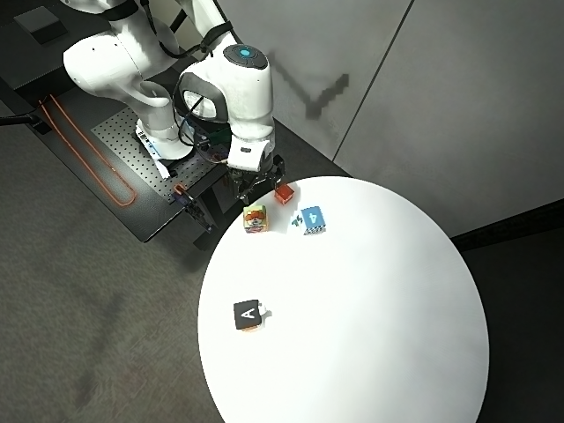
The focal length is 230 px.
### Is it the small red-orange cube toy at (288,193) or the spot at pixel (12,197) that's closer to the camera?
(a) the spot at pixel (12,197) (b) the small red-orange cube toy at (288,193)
(b) the small red-orange cube toy at (288,193)

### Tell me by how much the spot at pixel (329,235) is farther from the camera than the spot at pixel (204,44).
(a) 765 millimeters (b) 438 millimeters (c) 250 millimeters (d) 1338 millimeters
(b) 438 millimeters

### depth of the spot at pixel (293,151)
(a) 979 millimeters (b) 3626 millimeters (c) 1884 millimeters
(c) 1884 millimeters

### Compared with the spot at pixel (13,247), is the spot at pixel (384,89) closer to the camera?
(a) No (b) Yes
(b) Yes

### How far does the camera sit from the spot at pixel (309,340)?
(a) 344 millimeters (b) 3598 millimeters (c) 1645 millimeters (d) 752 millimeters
(d) 752 millimeters

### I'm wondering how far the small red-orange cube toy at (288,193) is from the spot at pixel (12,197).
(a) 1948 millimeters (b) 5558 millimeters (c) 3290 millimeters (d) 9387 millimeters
(a) 1948 millimeters

